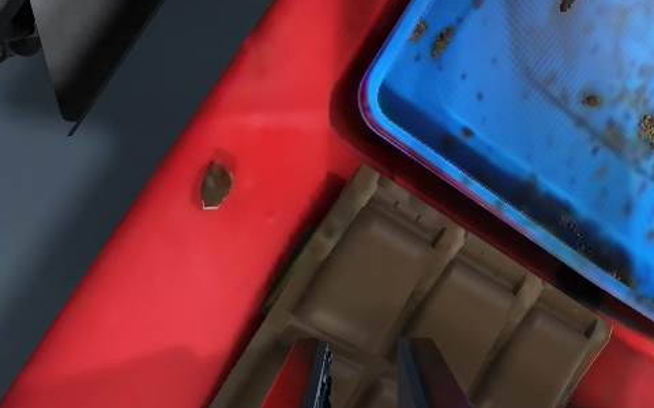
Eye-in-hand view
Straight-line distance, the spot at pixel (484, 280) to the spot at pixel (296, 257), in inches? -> about 2.4 inches
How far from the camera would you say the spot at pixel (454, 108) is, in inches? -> about 6.2 inches
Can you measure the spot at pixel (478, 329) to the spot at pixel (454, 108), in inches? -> about 2.8 inches
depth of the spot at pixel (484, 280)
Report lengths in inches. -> about 6.3 inches
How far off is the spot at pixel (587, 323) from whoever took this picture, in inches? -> about 6.8 inches
